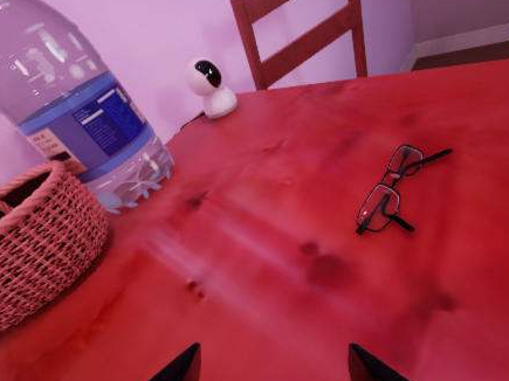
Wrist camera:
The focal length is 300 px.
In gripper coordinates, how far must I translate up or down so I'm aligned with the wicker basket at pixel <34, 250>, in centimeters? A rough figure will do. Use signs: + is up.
-5
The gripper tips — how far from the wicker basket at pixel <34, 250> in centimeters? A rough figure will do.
38
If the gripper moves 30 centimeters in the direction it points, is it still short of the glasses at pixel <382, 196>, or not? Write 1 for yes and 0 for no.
0
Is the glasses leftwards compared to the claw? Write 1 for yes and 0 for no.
0
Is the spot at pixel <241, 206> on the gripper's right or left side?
left
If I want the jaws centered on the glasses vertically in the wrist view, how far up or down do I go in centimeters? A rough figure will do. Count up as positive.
3
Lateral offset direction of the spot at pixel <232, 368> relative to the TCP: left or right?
left
